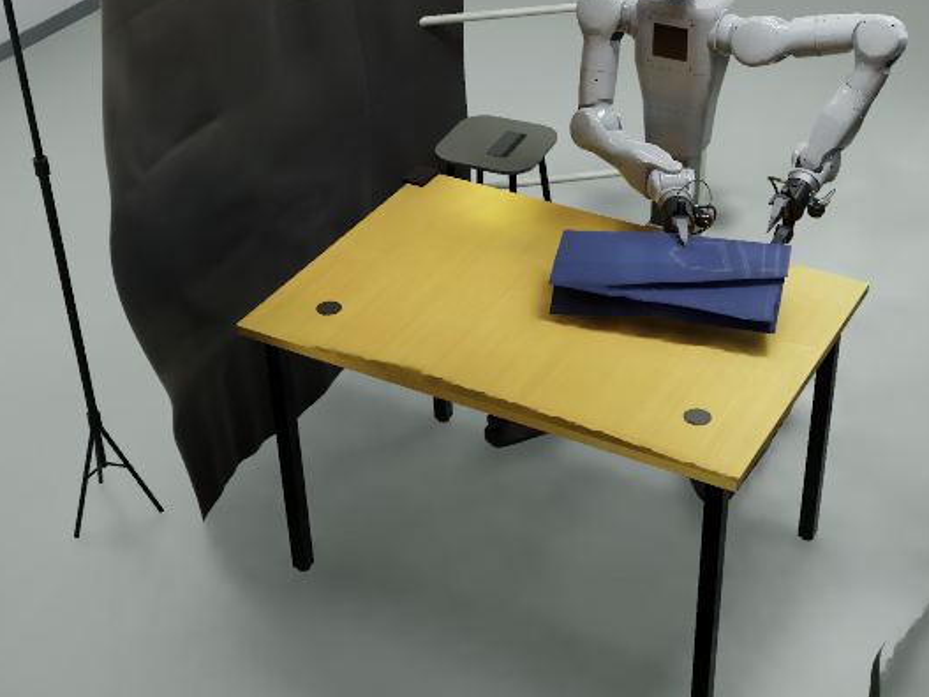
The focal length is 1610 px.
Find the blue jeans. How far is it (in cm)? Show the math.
Pixel: (649, 279)
Endpoints: (552, 268), (782, 288)
Apparent size = sqrt((782 - 552)**2 + (288 - 268)**2) = 231 px
Actual size ~ 50.8 cm
Distance from the camera = focal length * actual size / apparent size = 1610 * 50.8 / 231 = 354.1 cm
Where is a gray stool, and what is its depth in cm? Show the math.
Pixel: (501, 147)
Endpoints: (444, 137), (546, 163)
Apparent size = sqrt((546 - 444)**2 + (163 - 137)**2) = 105 px
Actual size ~ 30.2 cm
Distance from the camera = focal length * actual size / apparent size = 1610 * 30.2 / 105 = 463.1 cm
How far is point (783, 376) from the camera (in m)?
3.40
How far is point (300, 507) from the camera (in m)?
3.91
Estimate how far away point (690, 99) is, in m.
3.87
